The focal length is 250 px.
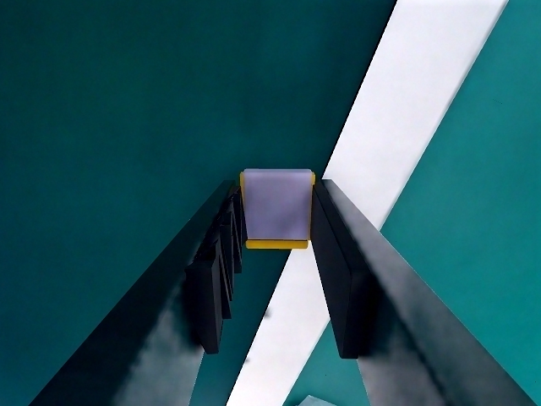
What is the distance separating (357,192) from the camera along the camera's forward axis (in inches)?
4.55

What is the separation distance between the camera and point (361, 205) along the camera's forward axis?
118 mm

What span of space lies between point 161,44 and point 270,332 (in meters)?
0.155

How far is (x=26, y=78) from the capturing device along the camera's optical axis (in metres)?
0.104

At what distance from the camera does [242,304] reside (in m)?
0.146

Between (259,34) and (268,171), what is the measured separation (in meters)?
0.058

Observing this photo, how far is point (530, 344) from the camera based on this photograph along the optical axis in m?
0.150

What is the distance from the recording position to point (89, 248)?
13.4 cm

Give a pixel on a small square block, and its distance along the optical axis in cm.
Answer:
(271, 205), 8.1 cm

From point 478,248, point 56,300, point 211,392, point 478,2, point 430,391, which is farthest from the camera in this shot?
point 211,392

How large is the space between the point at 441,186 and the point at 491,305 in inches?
3.25

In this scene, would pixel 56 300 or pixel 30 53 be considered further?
pixel 56 300

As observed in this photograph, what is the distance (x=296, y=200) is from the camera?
0.264 ft

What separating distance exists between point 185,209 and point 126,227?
34mm

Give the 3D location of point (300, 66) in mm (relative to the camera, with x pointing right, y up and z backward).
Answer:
(12, 54, -100)

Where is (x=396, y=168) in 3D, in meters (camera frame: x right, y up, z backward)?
(0.056, 0.015, -0.111)

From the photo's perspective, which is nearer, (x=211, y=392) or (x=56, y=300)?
(x=56, y=300)

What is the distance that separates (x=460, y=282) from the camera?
0.134 meters
